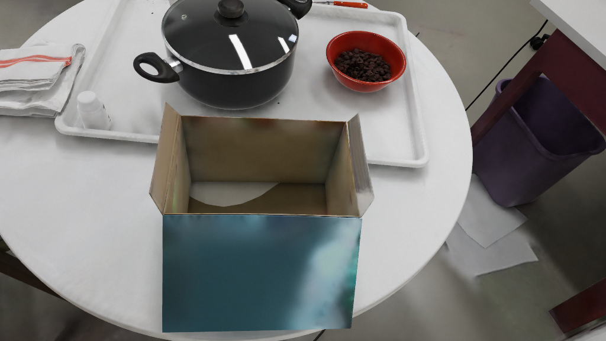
> Distance between the red bowl at 391,52 and the black pot at 242,93 please
Options: 0.500 meters | 0.235 meters | 0.343 meters | 0.161 meters
0.343 meters
> How far into the scene is the sheet at 480,209, counting from the camera?
Options: 2.853 meters | 0.957 meters | 0.554 meters | 1.652 meters
1.652 meters
> What's the length of the vector from the sheet at 480,209 to the white small bottle at 89,112?
Options: 1.441 meters | 0.983 meters | 2.114 meters
1.441 meters
